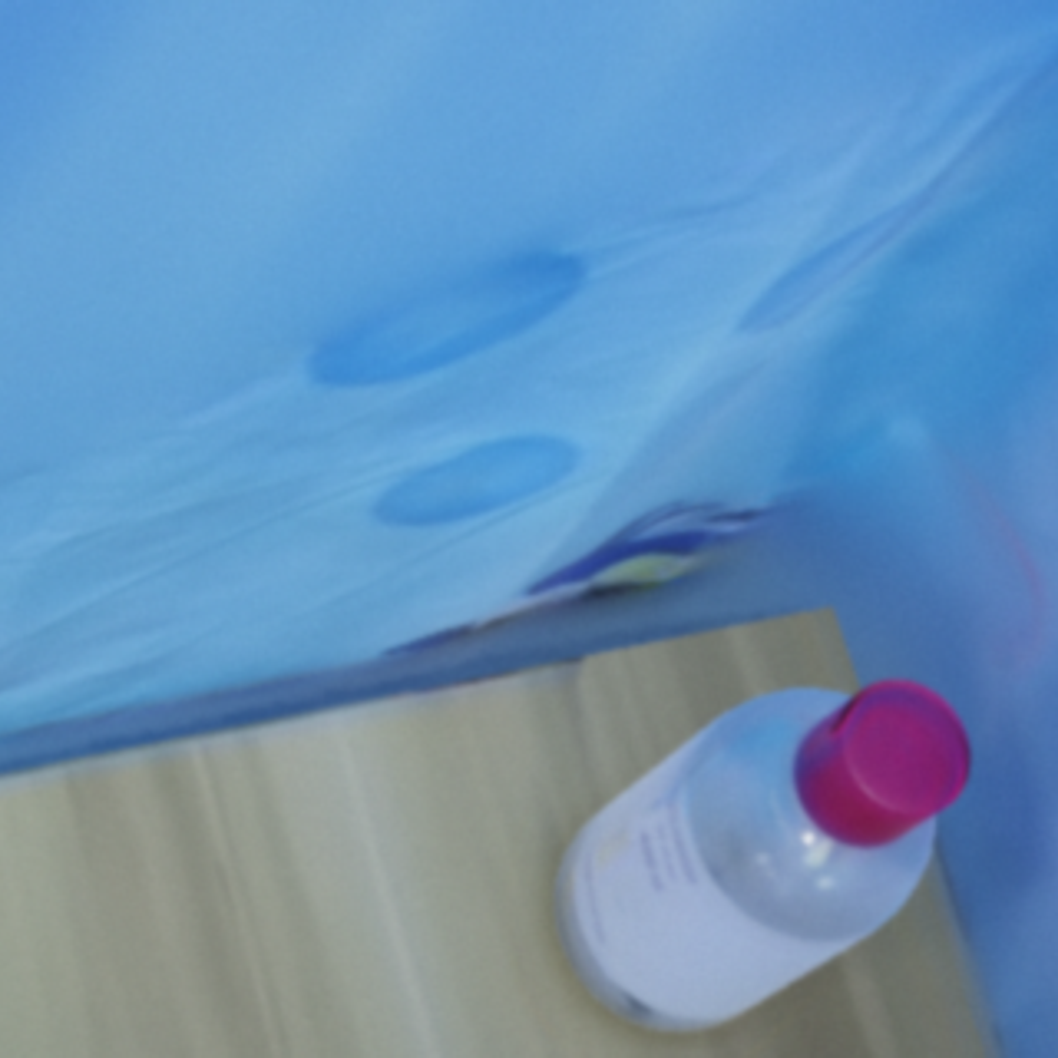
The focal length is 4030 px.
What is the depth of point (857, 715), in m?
1.099
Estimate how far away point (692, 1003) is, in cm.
120.7
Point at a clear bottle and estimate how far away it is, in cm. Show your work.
Location: (712, 844)
Opposite edges: (661, 762), (808, 971)
Apparent size = √((808 - 661)² + (971 - 762)²) = 256 px
Physical size ≈ 7.4 cm
Distance from the camera = focal length × physical size / apparent size = 4030 × 7.4 / 256 = 116.5 cm
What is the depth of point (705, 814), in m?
1.138
